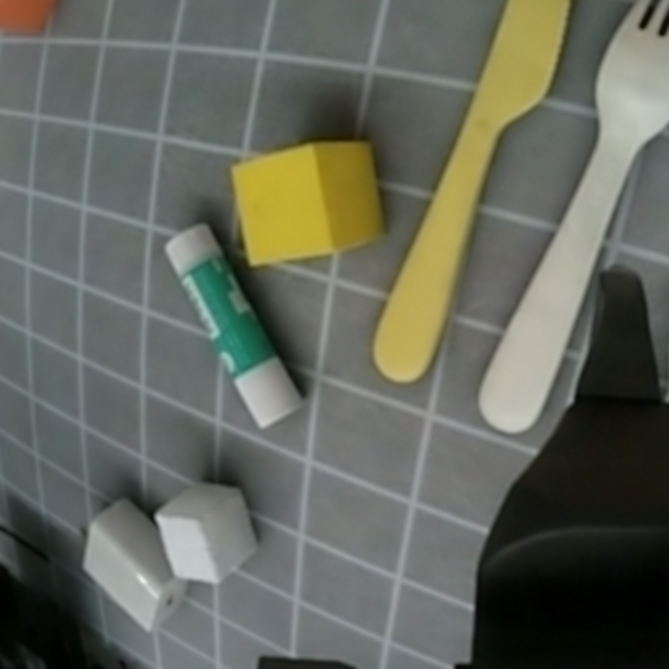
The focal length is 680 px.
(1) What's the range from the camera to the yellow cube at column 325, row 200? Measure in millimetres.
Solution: 204 millimetres.
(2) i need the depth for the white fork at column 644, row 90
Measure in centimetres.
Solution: 16.7 centimetres.
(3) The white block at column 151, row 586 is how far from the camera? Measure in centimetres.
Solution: 31.1 centimetres.
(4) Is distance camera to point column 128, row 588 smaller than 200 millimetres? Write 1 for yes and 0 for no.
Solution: 0
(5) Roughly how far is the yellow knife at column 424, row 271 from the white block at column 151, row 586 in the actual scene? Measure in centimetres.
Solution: 20.8 centimetres.
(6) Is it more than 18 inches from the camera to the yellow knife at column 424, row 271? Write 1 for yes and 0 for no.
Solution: 0
